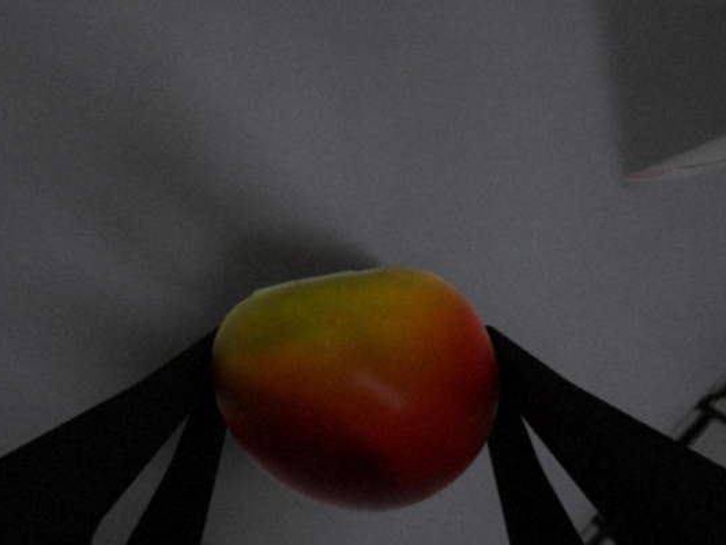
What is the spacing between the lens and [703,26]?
17.8 cm

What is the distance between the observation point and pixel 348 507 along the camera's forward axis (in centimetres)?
8.5

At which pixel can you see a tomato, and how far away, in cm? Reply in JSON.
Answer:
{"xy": [376, 435], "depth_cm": 7.3}

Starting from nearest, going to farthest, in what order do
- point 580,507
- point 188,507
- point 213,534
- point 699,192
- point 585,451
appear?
point 585,451, point 188,507, point 213,534, point 699,192, point 580,507

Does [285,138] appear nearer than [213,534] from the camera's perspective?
Yes

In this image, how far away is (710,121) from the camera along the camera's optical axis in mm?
190

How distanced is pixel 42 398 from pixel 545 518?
161mm

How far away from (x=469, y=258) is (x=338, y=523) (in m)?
0.131

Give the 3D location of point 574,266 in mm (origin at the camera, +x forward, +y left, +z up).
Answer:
(189, -94, 3)

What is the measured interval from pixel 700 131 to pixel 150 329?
9.66 inches

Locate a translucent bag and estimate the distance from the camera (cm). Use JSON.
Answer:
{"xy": [692, 165], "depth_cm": 16.7}

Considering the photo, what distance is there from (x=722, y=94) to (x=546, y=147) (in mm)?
90

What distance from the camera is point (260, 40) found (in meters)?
0.138

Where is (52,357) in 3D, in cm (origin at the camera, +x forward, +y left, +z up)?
(14.3, 10.7, -2.9)

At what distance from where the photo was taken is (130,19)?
0.128 meters

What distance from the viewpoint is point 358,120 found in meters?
0.152

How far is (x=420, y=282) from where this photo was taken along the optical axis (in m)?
0.087

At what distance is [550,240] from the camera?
7.19 inches
